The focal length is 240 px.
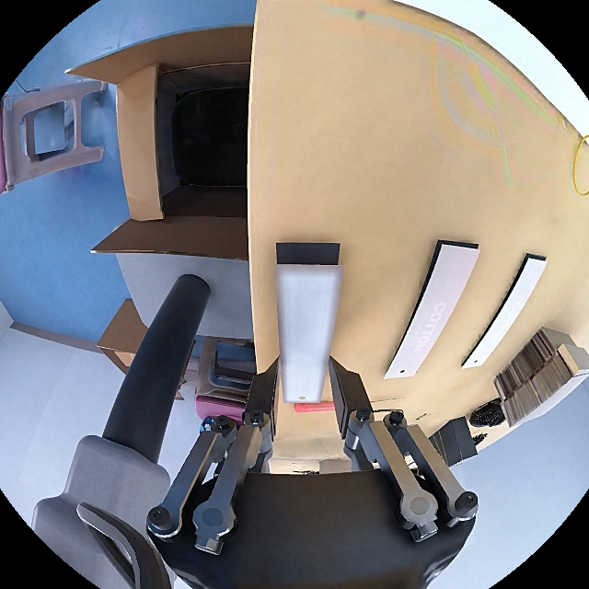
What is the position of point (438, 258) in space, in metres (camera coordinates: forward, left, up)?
(0.116, -0.079, 0.020)

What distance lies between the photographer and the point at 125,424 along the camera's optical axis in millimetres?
336

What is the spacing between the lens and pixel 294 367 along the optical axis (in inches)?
5.88

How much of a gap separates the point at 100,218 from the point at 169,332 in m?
0.777

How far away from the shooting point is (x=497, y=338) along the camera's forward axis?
164 millimetres

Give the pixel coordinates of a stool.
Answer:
(72, 135)

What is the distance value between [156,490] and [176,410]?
94.8 centimetres

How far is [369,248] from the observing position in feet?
0.396

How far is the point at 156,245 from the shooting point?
0.404 meters

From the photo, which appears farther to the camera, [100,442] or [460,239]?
[100,442]

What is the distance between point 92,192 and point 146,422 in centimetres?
99.0

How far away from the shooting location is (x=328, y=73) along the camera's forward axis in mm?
68

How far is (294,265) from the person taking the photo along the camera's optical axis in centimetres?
10.3

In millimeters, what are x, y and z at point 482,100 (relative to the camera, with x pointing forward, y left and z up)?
(64, -91, 93)

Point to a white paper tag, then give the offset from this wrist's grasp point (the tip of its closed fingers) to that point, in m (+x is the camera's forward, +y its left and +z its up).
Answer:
(519, 290), offset (-0.020, -0.166, 0.043)

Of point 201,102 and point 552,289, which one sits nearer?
point 552,289

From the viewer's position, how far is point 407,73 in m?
0.064

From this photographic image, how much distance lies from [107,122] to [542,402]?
1.314 metres

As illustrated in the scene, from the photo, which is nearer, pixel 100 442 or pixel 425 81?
pixel 425 81
